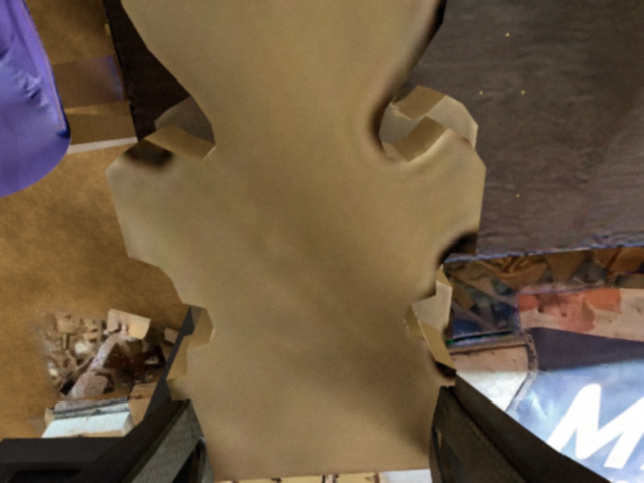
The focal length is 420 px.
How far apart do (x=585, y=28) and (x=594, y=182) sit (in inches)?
1.85

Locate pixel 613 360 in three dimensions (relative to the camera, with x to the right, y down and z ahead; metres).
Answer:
(0.499, 0.204, 0.713)

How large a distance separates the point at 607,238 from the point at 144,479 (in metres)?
0.154

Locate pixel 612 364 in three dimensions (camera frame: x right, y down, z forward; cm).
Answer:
(49.7, 21.1, 71.1)

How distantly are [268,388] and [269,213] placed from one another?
3.7 cm

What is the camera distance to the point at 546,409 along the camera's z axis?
0.738m

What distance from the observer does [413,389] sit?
0.275 ft

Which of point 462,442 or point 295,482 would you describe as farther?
point 295,482

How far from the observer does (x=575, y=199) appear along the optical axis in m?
0.137

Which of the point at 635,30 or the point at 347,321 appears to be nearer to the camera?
the point at 347,321

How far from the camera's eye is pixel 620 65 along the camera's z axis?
0.391 feet

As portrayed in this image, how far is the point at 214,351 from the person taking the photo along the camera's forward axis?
3.07 inches

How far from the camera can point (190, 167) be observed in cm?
6.4

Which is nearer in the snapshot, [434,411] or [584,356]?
[434,411]

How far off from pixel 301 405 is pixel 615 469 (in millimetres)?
1015

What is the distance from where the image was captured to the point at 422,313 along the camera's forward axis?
0.105m

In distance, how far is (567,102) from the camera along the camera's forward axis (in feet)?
0.404
